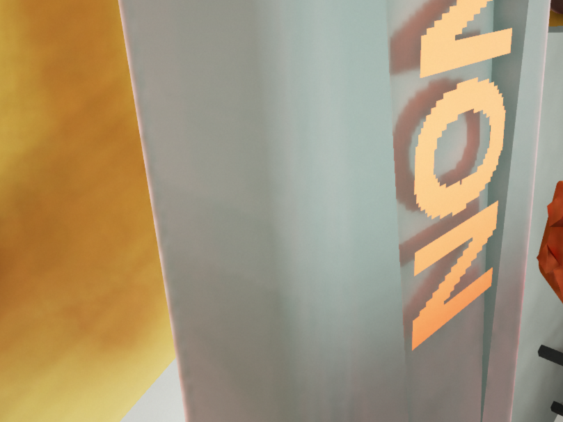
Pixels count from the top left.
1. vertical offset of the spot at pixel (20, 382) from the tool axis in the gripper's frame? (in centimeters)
5.4 centimeters down
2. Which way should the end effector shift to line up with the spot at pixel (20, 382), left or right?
Left
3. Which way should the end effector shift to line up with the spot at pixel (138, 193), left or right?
Left
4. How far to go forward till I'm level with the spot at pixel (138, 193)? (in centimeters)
5.5 centimeters
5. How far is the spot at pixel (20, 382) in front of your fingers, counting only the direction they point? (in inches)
1.1 inches
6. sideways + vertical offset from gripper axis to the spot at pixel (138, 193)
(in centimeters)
2.9 centimeters left, then 2.4 centimeters down
